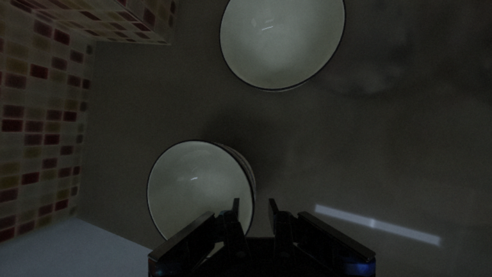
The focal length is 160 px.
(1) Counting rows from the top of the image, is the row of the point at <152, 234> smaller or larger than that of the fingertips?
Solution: The row number is larger for the point at <152, 234>.
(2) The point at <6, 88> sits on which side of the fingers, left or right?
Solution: Hmm, left.
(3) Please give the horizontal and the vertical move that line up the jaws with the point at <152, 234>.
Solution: Move 209 mm left and 129 mm down to align with the point at <152, 234>.
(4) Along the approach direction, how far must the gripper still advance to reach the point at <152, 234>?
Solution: 147 mm along the approach axis.
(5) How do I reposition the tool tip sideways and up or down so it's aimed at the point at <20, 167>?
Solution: 424 mm left and 25 mm up, then it's aligned.
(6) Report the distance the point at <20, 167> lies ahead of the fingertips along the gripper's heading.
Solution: It's 105 mm.
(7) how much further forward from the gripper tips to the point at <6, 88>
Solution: 78 mm.
